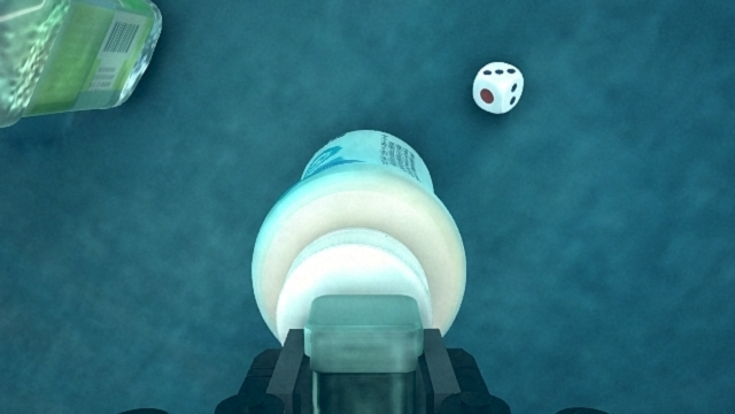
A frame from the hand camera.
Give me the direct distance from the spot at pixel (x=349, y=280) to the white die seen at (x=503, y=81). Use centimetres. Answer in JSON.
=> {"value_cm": 16.5}
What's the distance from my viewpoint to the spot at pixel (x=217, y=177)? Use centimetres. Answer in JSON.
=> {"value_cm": 32.4}
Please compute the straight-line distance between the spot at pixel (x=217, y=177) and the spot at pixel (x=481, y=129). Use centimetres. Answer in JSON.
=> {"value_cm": 13.5}
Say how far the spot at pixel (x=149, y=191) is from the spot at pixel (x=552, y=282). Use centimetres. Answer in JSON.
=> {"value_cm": 21.3}
